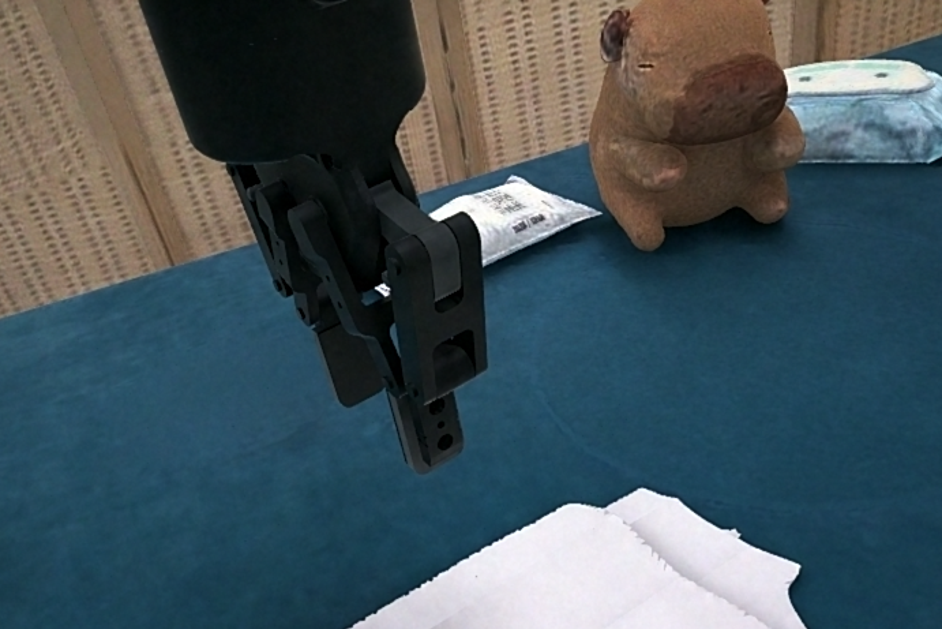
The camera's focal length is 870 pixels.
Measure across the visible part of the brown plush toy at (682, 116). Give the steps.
Real size ≈ 14.7 cm
Edge pixels: (589, 139), (787, 92)
Size in the image = √((787 - 589)² + (139 - 92)²) = 204 px
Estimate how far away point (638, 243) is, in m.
0.65
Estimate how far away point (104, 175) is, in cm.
134.8
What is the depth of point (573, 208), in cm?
70.7
